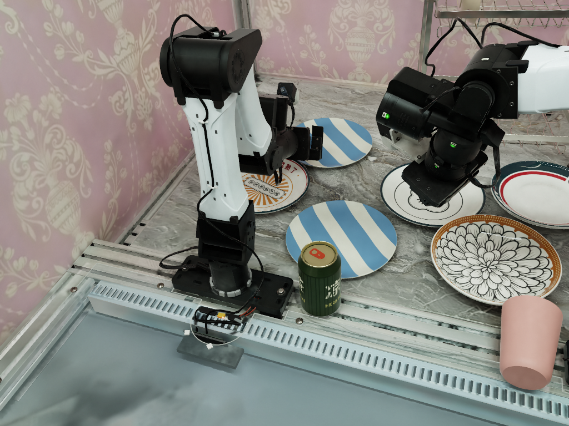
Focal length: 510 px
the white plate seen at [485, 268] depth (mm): 857
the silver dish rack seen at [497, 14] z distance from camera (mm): 873
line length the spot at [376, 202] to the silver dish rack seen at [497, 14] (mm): 395
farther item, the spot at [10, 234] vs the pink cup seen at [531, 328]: spot at [10, 234]
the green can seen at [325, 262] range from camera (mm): 749
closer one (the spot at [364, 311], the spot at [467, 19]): spot at [364, 311]
